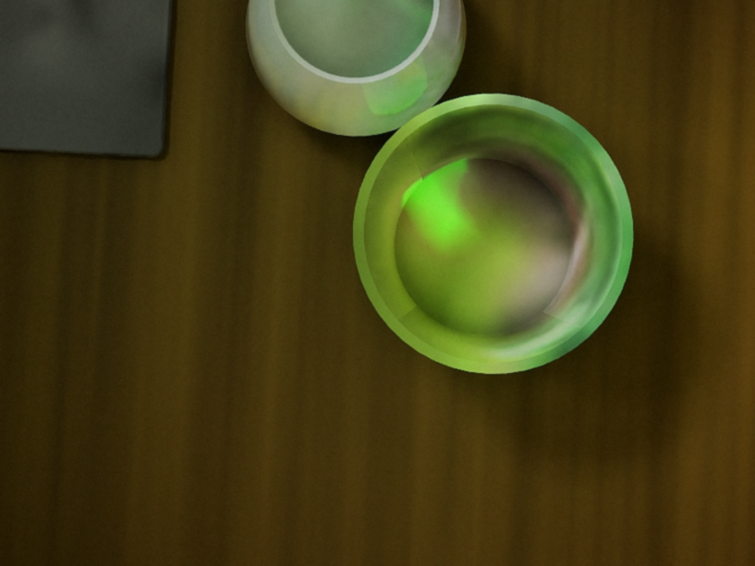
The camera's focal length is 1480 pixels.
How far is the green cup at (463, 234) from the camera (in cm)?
39.6
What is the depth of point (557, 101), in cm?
44.3
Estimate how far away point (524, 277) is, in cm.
43.6
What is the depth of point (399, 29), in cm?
43.8
